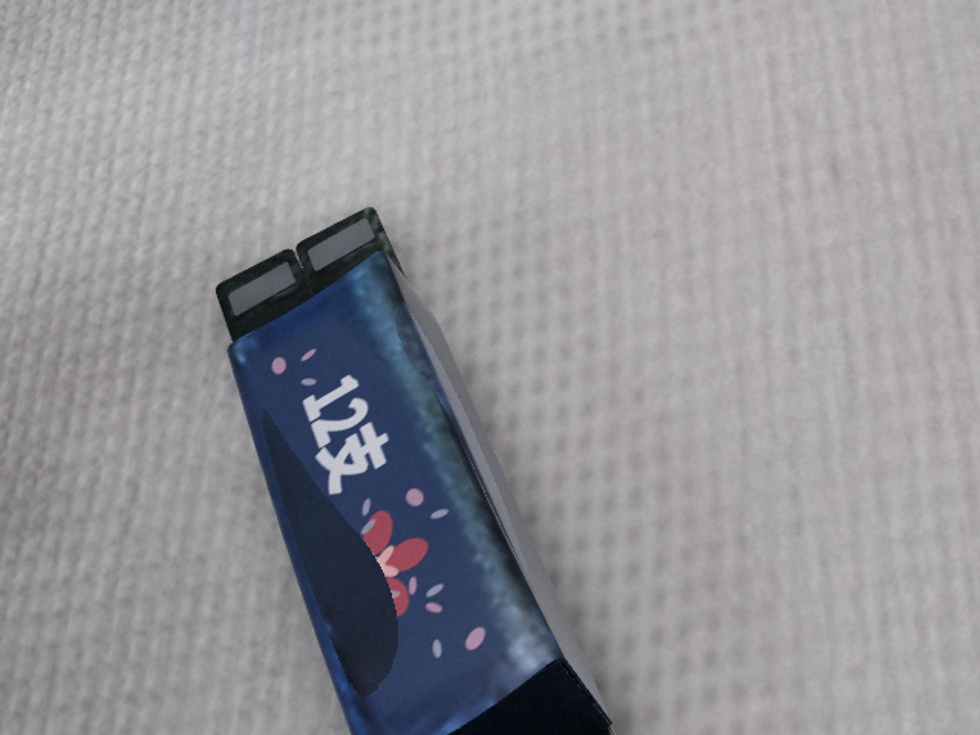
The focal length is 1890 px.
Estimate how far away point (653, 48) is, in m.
0.65
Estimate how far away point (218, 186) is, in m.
0.70
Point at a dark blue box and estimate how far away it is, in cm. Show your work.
Position in the image: (392, 492)
Edge pixels: (295, 574), (508, 483)
Apparent size = √((508 - 295)² + (574 - 483)²) = 232 px
True size ≈ 6.7 cm
Depth = focal length · true size / apparent size = 1890 · 6.7 / 232 = 54.6 cm
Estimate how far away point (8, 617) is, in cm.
62.2
